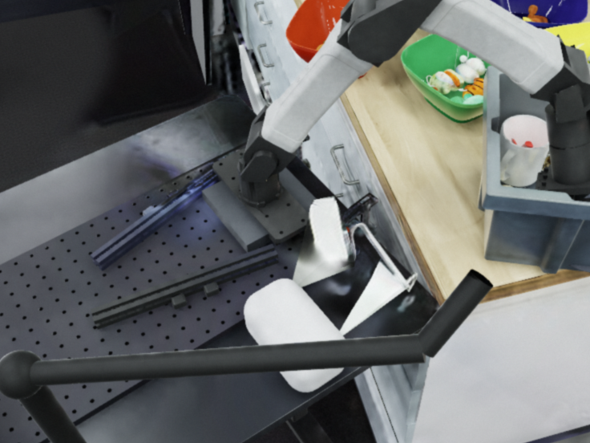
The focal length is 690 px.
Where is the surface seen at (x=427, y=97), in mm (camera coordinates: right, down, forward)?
(233, -218, 1213)

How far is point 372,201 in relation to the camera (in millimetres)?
1096

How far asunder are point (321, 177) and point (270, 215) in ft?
2.000

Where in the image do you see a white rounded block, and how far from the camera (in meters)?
(264, 314), 0.920 meters

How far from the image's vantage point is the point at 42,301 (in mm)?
1022

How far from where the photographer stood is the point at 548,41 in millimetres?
830

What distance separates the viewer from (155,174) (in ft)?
3.932

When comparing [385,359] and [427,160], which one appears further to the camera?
[427,160]

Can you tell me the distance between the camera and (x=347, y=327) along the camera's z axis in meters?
0.916

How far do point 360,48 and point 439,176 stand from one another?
0.386 m

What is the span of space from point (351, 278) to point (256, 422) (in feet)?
0.869

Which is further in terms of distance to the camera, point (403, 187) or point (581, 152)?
point (403, 187)

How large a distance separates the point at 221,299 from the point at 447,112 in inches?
20.20

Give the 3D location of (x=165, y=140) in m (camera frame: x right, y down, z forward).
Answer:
(-0.234, -0.147, 1.253)

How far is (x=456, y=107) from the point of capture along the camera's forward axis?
1143 mm

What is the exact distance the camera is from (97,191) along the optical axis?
1.177 metres

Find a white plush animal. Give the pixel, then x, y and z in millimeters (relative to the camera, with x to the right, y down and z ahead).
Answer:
(466, 71), at (313, -274, 1263)

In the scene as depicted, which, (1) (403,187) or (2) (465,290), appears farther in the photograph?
(1) (403,187)

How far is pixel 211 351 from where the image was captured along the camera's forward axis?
57.0cm
